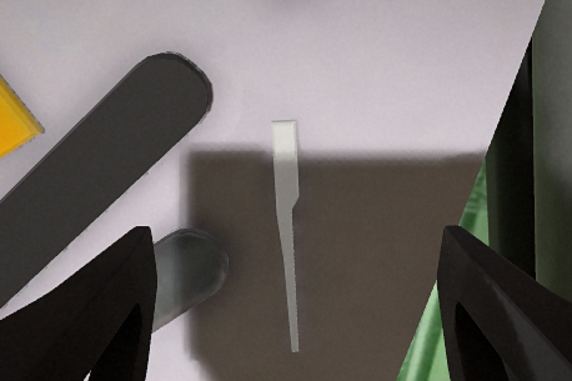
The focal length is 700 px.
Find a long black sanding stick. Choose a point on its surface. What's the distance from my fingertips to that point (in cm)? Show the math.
Where the fingertips would meet: pixel (297, 251), depth ≈ 13.4 cm
Long black sanding stick: pixel (76, 176), depth ≈ 17.9 cm
Ahead = object depth - fingertip depth = 17.9 - 13.4 = 4.5 cm
Right of the fingertips ≈ -5.6 cm
Down from the fingertips ≈ -1.3 cm
Distance = √(ahead² + right² + down²) = √(4.5² + (-5.6)² + (-1.3)²) = 7.3 cm
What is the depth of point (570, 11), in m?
0.306
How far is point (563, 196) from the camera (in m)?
0.343
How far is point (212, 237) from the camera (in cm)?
19.1
